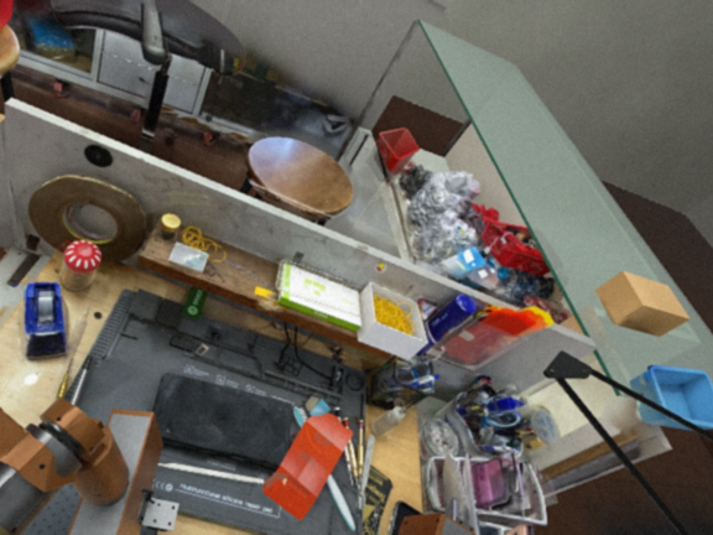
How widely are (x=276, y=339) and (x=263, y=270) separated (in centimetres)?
15.9

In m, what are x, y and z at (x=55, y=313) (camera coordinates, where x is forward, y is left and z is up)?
(0.647, 0.433, -0.067)

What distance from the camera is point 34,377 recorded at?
613 millimetres

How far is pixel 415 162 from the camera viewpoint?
2094 millimetres

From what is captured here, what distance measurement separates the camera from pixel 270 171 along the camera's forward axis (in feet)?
4.307

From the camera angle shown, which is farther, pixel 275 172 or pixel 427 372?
pixel 275 172

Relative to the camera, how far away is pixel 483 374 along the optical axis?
1010 mm

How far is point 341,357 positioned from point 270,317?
0.524 feet

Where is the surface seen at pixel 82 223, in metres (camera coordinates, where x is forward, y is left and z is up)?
(0.757, 0.458, 0.074)

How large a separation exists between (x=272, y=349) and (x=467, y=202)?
985mm

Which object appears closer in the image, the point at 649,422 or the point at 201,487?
the point at 201,487

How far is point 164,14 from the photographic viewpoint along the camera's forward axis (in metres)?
1.607

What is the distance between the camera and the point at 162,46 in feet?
4.721

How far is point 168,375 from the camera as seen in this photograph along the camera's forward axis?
0.692 metres

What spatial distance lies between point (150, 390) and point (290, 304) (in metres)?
0.242

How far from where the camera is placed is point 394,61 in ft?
6.275

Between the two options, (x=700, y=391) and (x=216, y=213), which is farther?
(x=700, y=391)
